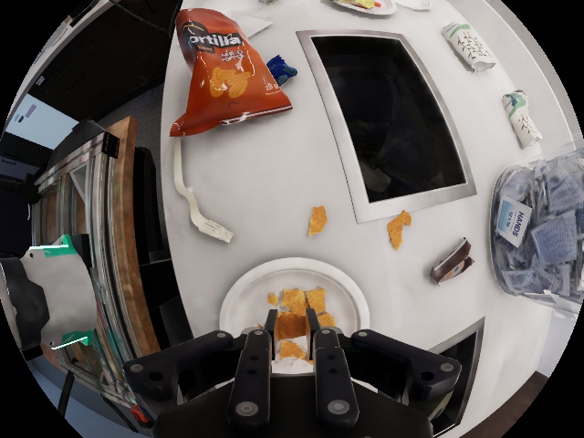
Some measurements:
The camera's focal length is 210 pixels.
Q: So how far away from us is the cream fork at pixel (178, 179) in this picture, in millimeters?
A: Its depth is about 200 mm.
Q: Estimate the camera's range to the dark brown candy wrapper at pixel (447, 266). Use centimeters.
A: It's roughly 18.3 cm from the lens.
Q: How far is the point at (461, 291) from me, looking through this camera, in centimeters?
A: Roughly 19.4 cm from the viewpoint.
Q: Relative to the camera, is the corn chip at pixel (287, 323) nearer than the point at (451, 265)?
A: Yep
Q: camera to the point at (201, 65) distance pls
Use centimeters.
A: Roughly 13.8 cm.
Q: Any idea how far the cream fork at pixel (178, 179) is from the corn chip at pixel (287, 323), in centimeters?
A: 18.0 cm
